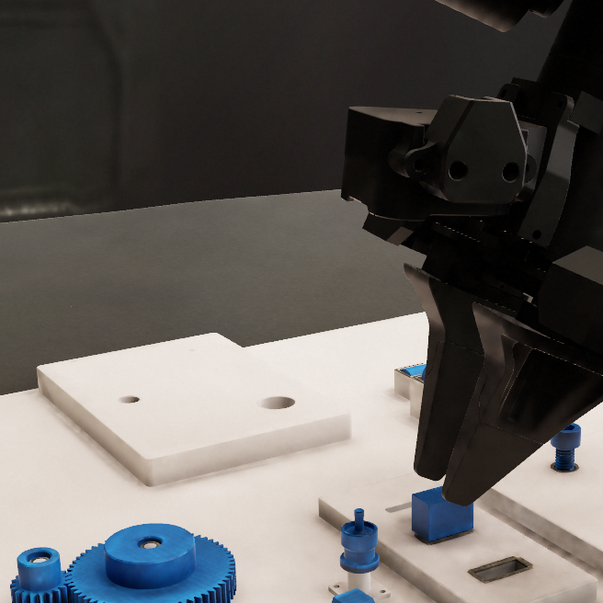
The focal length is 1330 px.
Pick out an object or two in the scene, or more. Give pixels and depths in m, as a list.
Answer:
- small blue gear [40, 600]: 0.468 m
- blue round disc [100, 585]: 0.474 m
- blue stepped cylinder [355, 555]: 0.473 m

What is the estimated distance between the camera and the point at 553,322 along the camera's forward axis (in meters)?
0.399

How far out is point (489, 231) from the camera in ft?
1.588

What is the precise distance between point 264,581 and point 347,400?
0.640 ft

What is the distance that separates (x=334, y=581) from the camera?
19.40 inches

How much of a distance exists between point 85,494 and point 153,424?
0.181 feet

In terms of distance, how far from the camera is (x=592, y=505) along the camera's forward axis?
20.87 inches

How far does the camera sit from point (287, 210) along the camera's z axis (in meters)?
1.149

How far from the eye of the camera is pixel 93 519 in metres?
0.550

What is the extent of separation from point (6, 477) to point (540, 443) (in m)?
0.256

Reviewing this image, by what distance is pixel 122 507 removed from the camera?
56.1cm

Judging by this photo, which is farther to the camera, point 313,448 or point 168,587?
point 313,448

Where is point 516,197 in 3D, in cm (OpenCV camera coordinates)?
(7.0, -3.4, 43.4)

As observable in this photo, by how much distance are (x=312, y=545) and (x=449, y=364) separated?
96 mm

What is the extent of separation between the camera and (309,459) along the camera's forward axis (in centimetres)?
60.6

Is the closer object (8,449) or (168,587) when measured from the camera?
(168,587)

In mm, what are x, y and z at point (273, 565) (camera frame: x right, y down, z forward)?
(-11, 102, 506)
